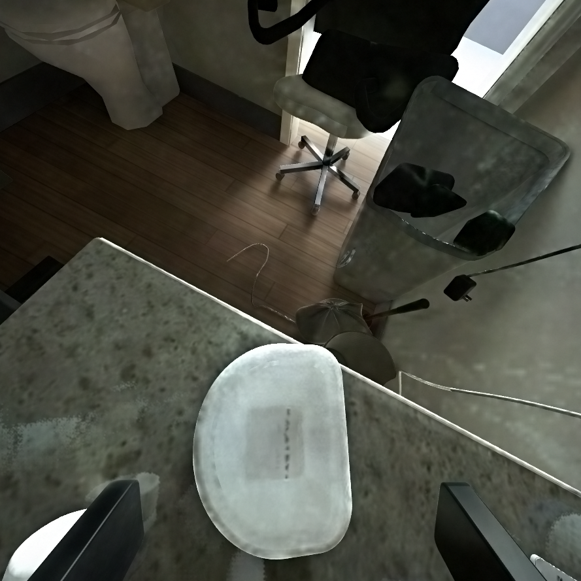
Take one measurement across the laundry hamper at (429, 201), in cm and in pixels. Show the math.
Real span: about 38.0 cm
Edge pixels: (376, 173), (507, 242)
Apparent span = sqrt((507 - 376)^2 + (242 - 173)^2) = 148 px
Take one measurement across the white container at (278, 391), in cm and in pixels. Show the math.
Real span: about 6.3 cm
Edge pixels: (192, 457), (347, 446)
Apparent span = sqrt((347 - 192)^2 + (457 - 446)^2) = 155 px
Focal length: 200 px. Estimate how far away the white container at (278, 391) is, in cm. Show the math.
Distance from the camera = focal length * real span / apparent span = 200 * 6.3 / 155 = 8.1 cm
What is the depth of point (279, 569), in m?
0.092
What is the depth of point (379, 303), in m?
1.101
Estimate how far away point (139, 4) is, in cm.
97.9
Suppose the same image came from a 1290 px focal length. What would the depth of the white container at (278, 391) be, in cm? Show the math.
Distance from the camera = focal length * real span / apparent span = 1290 * 6.3 / 155 = 52.4 cm
